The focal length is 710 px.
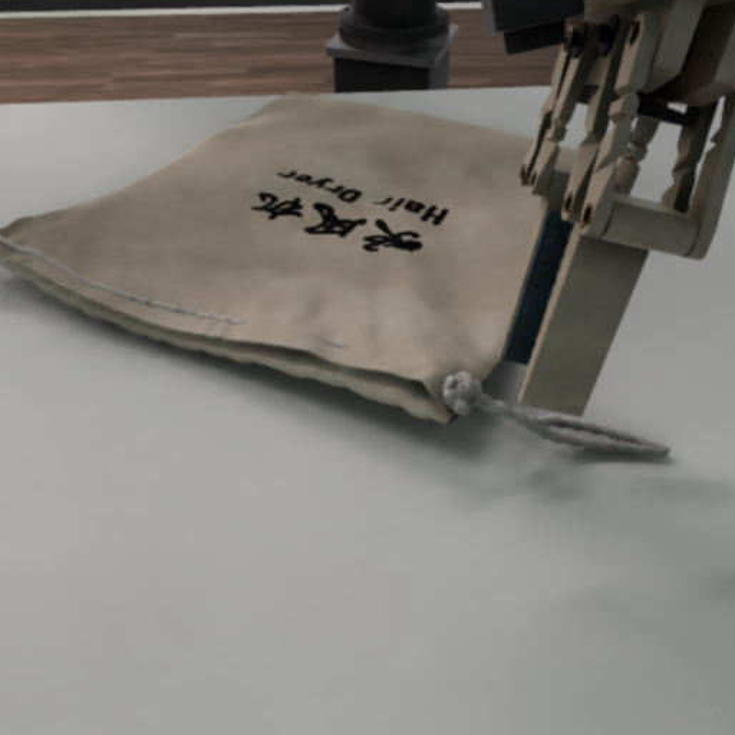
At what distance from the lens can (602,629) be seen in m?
0.222

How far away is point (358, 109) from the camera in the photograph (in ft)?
1.688

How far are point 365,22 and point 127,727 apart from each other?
804 millimetres

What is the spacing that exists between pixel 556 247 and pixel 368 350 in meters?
0.085

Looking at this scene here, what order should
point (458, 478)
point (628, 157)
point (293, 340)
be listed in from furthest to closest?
point (293, 340), point (458, 478), point (628, 157)

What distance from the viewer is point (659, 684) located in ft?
0.685

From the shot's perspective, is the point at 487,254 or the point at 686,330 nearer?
the point at 686,330

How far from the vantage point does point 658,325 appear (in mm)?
337

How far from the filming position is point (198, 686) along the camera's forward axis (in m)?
0.210

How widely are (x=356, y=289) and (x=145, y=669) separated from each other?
19.2cm

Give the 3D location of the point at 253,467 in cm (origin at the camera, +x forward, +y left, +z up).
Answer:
(27.3, 4.3, -3.8)

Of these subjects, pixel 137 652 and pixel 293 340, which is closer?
pixel 137 652

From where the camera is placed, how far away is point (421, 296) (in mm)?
341

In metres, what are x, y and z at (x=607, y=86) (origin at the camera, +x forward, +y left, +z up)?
(0.183, -0.063, 0.073)

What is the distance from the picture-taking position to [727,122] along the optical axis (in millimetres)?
170

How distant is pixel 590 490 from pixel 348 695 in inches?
4.58

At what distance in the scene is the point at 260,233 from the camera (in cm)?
39.1
